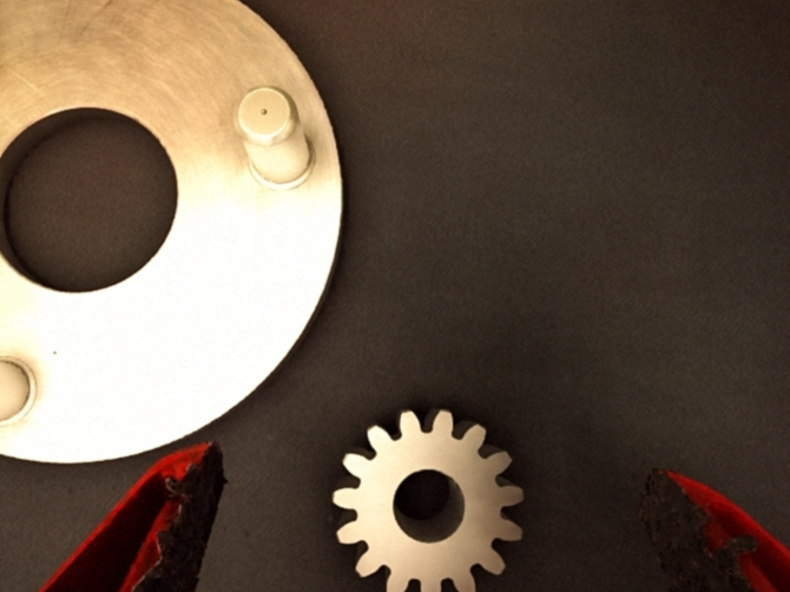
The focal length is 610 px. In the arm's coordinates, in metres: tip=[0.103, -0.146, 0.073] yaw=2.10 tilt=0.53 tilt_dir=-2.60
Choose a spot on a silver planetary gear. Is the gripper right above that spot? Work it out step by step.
Silver planetary gear: pixel (475, 485)
Where the gripper would land: (414, 461)
Offset right in the image: about 0.012 m
Offset up in the image: about -0.003 m
Image right, in the arm's axes = (cos(yaw), sin(yaw)) = (cos(2.10), sin(2.10)) = (-0.505, 0.863)
Image up, in the arm's axes = (-sin(yaw), cos(yaw)) = (-0.863, -0.505)
Move = offset right * image right + offset up * image up = 0.012 * (-0.505, 0.863) + (-0.003) * (-0.863, -0.505) = (-0.003, 0.012) m
New position = tip + move = (0.103, -0.146) + (-0.003, 0.012) = (0.100, -0.134) m
Distance to move = sqrt((-0.003)^2 + 0.012^2) = 0.012 m
Lined up (within 0.02 m)? 0.012 < 0.02, so yes
